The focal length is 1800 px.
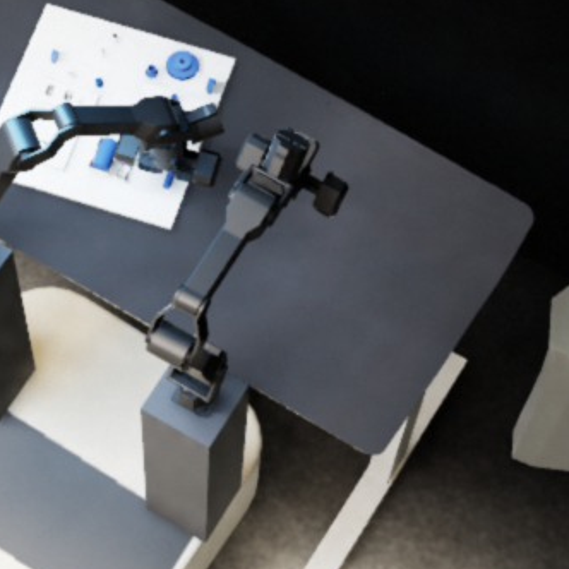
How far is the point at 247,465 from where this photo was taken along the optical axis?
12.132 ft

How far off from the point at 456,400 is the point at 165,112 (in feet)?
4.377

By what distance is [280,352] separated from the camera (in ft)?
10.464

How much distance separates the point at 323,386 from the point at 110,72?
744 millimetres

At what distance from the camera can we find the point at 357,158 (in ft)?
11.034

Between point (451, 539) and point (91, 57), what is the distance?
1.346 metres

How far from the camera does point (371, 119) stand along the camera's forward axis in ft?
11.156

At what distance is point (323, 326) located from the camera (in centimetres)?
321.5

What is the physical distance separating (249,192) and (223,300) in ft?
1.543

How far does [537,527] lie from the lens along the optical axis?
156.78 inches

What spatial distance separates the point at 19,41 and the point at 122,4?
21.4 centimetres

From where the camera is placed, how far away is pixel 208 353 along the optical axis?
117.07 inches

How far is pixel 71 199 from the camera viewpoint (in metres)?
3.296

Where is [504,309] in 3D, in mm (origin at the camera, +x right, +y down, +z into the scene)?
(512, 58, 4202)

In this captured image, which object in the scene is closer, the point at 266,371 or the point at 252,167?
the point at 252,167

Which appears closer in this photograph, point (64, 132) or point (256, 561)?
point (64, 132)

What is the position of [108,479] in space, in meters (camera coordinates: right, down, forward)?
(-0.359, 0.398, 3.670)

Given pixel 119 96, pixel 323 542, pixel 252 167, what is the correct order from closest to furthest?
pixel 252 167, pixel 119 96, pixel 323 542

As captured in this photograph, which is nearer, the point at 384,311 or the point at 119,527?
the point at 384,311

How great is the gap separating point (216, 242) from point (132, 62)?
2.500ft

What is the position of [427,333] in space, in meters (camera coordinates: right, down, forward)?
(0.255, 0.087, 3.219)

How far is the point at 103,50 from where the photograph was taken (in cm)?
340.6

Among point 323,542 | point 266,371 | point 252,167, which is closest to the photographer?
point 252,167
